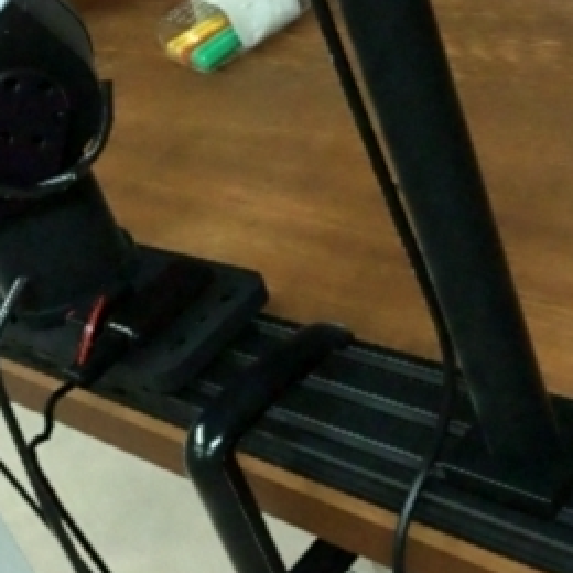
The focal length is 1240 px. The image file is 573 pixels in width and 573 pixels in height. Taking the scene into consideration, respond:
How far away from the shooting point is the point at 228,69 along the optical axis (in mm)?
812

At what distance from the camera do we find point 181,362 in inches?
19.88

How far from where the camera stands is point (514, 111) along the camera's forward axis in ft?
2.146

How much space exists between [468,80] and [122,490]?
1.093 m

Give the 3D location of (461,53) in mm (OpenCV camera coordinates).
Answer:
(102, -135, 724)

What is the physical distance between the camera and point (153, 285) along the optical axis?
1.749 feet

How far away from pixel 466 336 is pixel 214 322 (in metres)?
0.159

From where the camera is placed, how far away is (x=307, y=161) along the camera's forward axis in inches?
26.77

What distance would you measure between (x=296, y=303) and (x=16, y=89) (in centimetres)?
16.8

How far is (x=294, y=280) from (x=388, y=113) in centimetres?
26.0

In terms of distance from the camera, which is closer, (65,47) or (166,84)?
(65,47)

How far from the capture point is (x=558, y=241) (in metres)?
0.554

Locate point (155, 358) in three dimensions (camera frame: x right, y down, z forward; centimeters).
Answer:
(-5.4, 2.9, 51.3)

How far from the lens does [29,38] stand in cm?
48.4

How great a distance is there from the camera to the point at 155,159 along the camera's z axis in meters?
0.740

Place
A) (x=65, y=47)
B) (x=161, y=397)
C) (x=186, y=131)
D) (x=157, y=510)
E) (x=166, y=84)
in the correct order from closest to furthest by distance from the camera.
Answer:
(x=65, y=47), (x=161, y=397), (x=186, y=131), (x=166, y=84), (x=157, y=510)

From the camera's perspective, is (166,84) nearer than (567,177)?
No
